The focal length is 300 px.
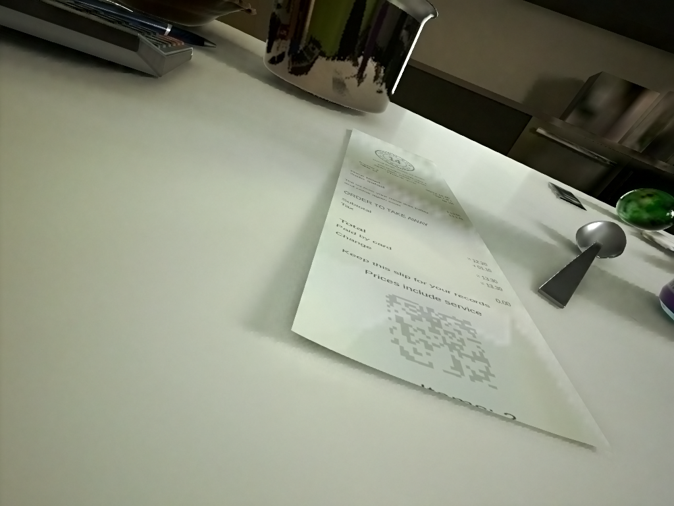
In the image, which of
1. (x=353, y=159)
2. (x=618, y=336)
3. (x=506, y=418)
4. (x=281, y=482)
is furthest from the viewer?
(x=353, y=159)

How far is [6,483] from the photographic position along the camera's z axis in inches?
1.52

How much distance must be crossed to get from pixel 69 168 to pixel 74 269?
0.150ft

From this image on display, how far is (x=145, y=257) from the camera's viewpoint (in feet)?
0.247

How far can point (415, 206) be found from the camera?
168 millimetres

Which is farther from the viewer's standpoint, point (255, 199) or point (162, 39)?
point (162, 39)

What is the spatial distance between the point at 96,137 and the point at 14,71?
0.210 ft

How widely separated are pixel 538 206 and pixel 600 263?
0.328 feet

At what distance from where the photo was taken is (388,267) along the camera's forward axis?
10.7 centimetres

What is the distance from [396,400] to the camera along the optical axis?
2.69 inches

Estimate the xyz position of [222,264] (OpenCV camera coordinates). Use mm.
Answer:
(-31, 3, 83)

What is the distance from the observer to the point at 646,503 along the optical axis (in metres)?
0.070

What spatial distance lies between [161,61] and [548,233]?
0.288 m

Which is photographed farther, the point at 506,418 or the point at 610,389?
the point at 610,389

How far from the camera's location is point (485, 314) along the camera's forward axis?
0.348 ft

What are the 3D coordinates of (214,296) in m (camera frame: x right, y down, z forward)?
(-0.030, 0.011, 0.073)

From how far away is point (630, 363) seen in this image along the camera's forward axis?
0.119 metres

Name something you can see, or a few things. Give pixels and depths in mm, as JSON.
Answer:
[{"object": "green ball", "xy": [650, 203], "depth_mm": 394}, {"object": "steel spoon", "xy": [606, 245], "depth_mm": 225}, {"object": "white paper sheet", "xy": [399, 240], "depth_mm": 127}, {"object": "grey calculator", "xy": [66, 28], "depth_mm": 134}]
